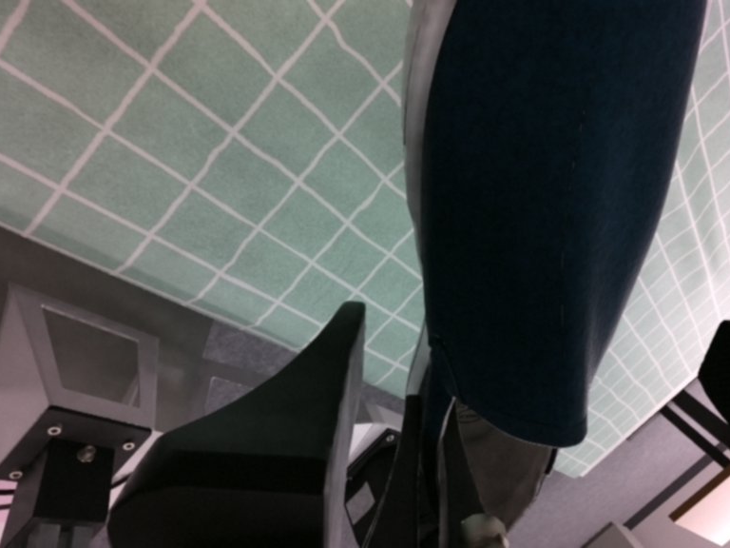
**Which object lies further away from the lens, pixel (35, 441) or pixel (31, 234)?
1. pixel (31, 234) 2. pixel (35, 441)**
2. pixel (35, 441)

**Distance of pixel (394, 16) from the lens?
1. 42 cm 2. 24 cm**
2. 24 cm

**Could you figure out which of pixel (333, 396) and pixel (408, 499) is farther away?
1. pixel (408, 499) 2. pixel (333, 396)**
1. pixel (408, 499)

